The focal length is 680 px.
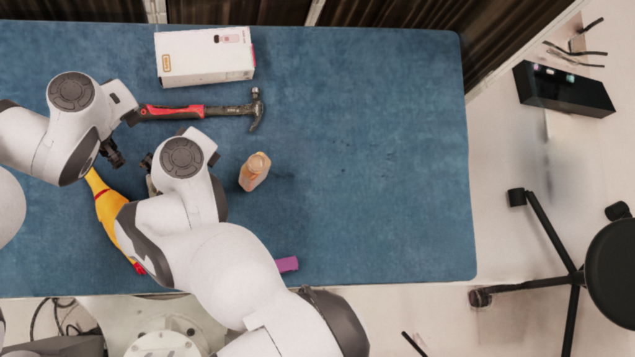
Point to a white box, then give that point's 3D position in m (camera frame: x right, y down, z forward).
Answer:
(172,54), at (-0.309, -0.266, 1.443)

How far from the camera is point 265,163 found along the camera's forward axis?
1368 mm

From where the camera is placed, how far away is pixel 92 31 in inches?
59.28

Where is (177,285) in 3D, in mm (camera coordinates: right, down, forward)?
(-193, 147, 927)

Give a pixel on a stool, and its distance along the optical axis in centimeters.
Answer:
(604, 287), 191.4 centimeters

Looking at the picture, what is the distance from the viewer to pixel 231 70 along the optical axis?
1460 mm

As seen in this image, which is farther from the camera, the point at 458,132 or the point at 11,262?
the point at 458,132

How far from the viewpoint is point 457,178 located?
1.594m

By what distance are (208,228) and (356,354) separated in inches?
10.53

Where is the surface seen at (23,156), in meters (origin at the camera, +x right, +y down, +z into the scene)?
(-0.455, -0.034, 1.045)

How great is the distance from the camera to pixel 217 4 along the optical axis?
1.701m

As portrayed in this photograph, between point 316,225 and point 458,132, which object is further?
point 458,132

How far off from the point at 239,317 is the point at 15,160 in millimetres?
494

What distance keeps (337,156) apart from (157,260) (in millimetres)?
701

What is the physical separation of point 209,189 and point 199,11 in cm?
76.2

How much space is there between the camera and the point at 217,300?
793mm

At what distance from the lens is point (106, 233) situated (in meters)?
1.432

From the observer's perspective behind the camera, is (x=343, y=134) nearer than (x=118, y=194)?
No

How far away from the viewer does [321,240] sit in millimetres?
1510
